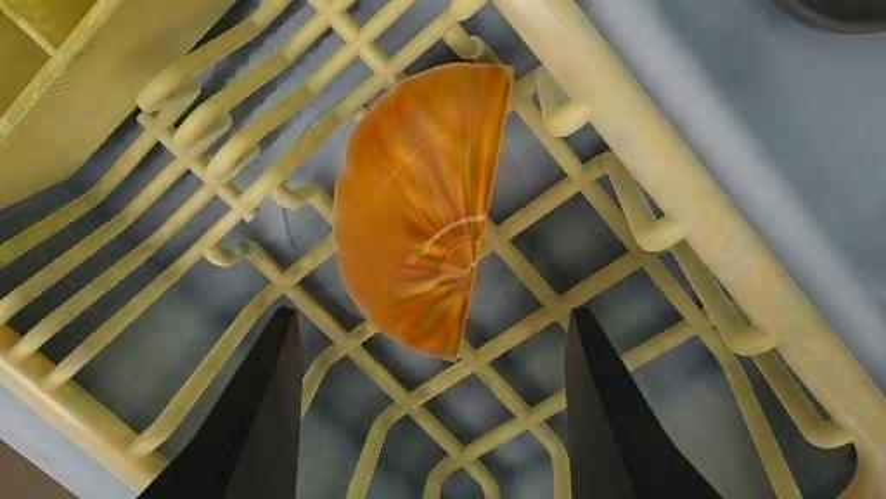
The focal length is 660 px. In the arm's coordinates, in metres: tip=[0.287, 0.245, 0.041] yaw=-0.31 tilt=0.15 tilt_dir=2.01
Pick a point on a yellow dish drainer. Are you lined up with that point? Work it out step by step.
Yellow dish drainer: at (61, 116)
Spot straight below the gripper: (443, 287)
Offset right in the picture ≈ -0.070 m
Offset up in the picture ≈ 0.029 m
Picture right, in the arm's axes = (cos(yaw), sin(yaw)) = (cos(-0.31), sin(-0.31)) = (0.952, -0.305)
Picture up, in the arm's axes = (-sin(yaw), cos(yaw)) = (0.305, 0.952)
Move = offset right · picture right + offset up · picture up = -0.070 · (0.952, -0.305) + 0.029 · (0.305, 0.952) = (-0.058, 0.049) m
Goal = tip + move = (0.287, 0.245) + (-0.058, 0.049) = (0.229, 0.294) m
Length of the move = √((-0.058)² + 0.049²) = 0.076 m
Lined up (within 0.02 m)? 0.076 ≥ 0.02, so no
